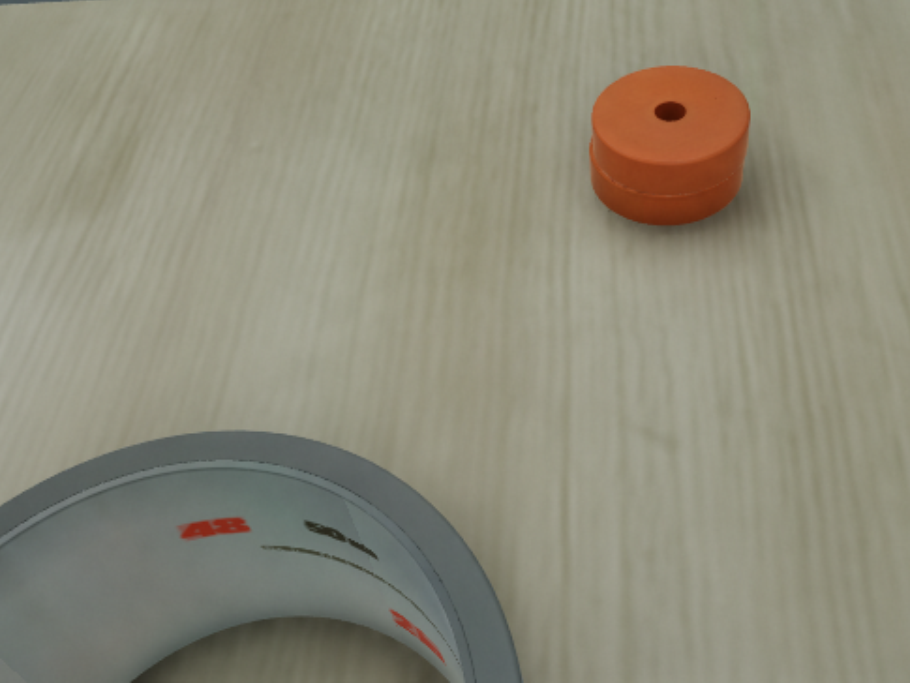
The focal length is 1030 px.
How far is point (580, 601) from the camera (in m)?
0.182
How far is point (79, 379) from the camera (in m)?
0.229
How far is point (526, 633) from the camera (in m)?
0.179
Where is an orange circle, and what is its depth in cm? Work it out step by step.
Pixel: (676, 124)
Edges: (591, 130), (748, 130)
Size in pixels = 748 - 591 = 157 px
Physical size ≈ 3.5 cm
Depth = focal length · physical size / size in pixels = 1030 · 3.5 / 157 = 23.0 cm
